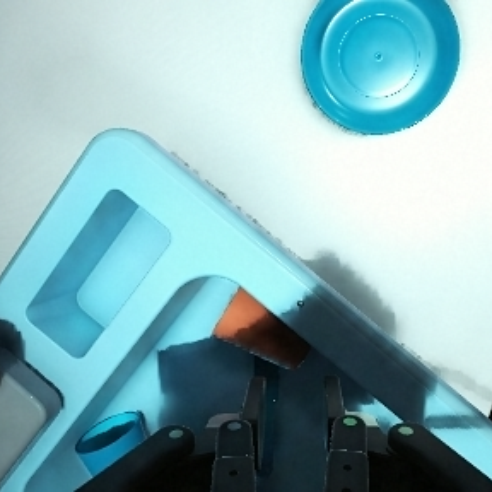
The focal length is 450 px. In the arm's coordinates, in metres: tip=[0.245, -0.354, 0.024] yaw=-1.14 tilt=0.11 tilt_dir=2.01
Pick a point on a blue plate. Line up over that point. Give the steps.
Blue plate: pixel (410, 41)
Where the gripper would land: (308, 347)
Error right in the picture ≈ 0.058 m
Error up in the picture ≈ 0.181 m
Picture right, in the arm's axes = (cos(yaw), sin(yaw)) = (cos(-1.14), sin(-1.14)) = (0.418, -0.909)
Picture up, in the arm's axes = (-sin(yaw), cos(yaw)) = (0.909, 0.418)
Move = error right · picture right + error up · picture up = 0.058 · (0.418, -0.909) + 0.181 · (0.909, 0.418) = (0.189, 0.023) m
Goal = tip + move = (0.245, -0.354) + (0.189, 0.023) = (0.434, -0.331) m
Distance to move = √(0.189² + 0.023²) = 0.190 m
Lined up already (within 0.02 m)? 0.190 ≥ 0.02, so no
